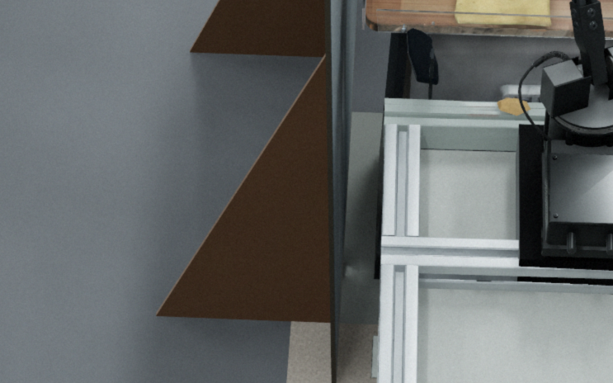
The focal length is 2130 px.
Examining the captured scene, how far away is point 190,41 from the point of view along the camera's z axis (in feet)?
10.31

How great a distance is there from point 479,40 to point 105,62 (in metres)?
0.81

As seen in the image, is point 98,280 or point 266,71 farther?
point 266,71

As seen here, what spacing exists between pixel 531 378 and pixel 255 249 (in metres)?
0.61

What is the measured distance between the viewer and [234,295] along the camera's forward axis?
2769 millimetres

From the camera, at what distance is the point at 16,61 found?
3117mm

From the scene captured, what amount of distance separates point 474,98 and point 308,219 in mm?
264

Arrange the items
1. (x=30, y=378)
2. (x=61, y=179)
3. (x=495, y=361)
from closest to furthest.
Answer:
(x=495, y=361) → (x=30, y=378) → (x=61, y=179)

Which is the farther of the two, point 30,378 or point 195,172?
point 195,172

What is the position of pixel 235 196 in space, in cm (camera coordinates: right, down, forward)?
(-8.7, 0.7, 261.8)

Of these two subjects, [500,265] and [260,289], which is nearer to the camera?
[500,265]

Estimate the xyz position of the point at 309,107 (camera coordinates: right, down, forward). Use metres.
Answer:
(0.004, -0.098, 2.489)

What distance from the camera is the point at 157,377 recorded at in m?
2.75

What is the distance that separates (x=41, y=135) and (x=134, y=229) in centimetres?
22.3

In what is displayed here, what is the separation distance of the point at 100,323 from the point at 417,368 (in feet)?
2.53

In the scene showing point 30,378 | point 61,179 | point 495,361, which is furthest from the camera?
point 61,179

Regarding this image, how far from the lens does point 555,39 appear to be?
247.0 centimetres

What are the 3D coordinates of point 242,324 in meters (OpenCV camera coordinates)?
(-0.085, 0.175, 2.801)

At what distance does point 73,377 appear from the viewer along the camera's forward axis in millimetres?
2747

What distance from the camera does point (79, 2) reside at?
319.6cm

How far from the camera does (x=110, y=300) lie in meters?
2.83

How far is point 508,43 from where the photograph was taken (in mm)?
2479

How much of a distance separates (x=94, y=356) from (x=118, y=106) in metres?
0.44
